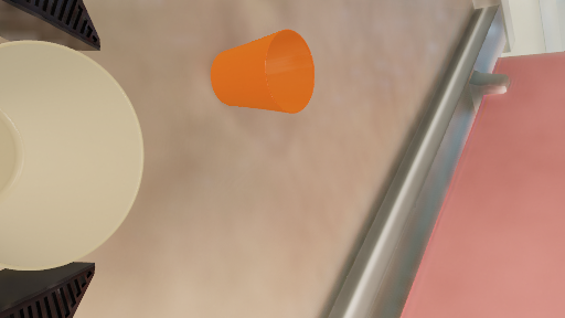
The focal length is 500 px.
(1) Give me the depth of the orange plastic cup at x=284, y=65. Roughly is fine. Reply in plain English.
Solution: 53 cm from the camera.
(2) please estimate depth for point x=46, y=24
Roughly is fine. Reply in plain English.
Solution: Approximately 16 cm.
(3) distance from camera to point x=87, y=22? Roughly is fine. Reply in plain English.
Solution: 18 cm or so.
(4) Is point x=40, y=305 out past 8.4 cm from the camera?
Solution: yes
(5) So how far away from us is point x=14, y=0 in this picture? Roughly is fine. Reply in plain English.
Solution: Close to 14 cm.
(6) Measure how far point x=46, y=24 and the orange plastic cup at x=284, y=65 are from each other. Roughly is fine. Reply in plain English.
Solution: Estimated: 39 cm.
(7) How much is the distance from point x=24, y=294 to point x=87, y=22? Roughly is fine. Reply in plain English.
Solution: roughly 9 cm
